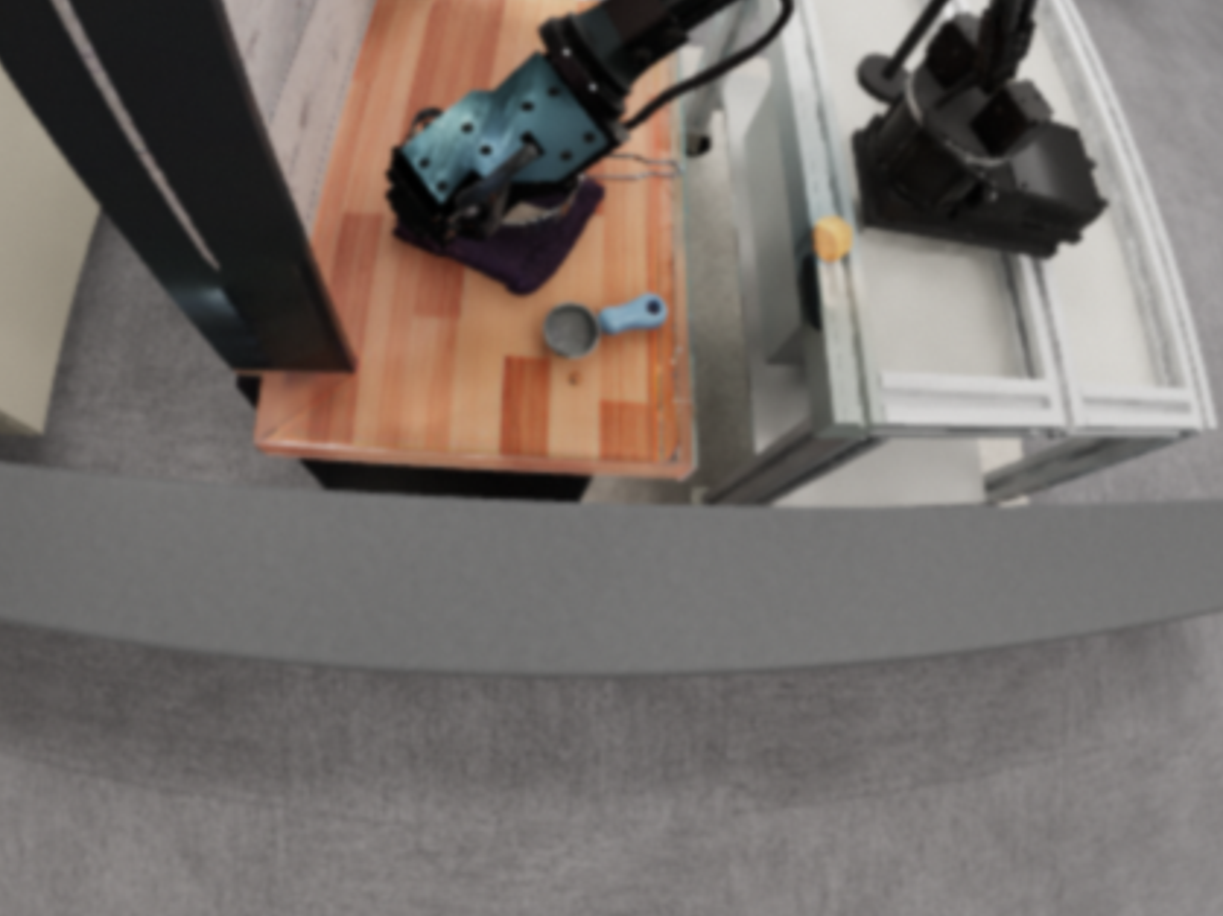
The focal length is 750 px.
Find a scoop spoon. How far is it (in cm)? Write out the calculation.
Location: (576, 331)
Opposite edges: (543, 333), (665, 319)
Span in the image = sqrt((665 - 543)^2 + (333 - 319)^2) = 123 px
Actual span ≈ 7.8 cm
Depth = focal length * actual span / span in the image = 750 * 7.8 / 123 = 47.6 cm
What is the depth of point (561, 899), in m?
0.84
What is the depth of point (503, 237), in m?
0.47
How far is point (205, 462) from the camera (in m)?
0.89
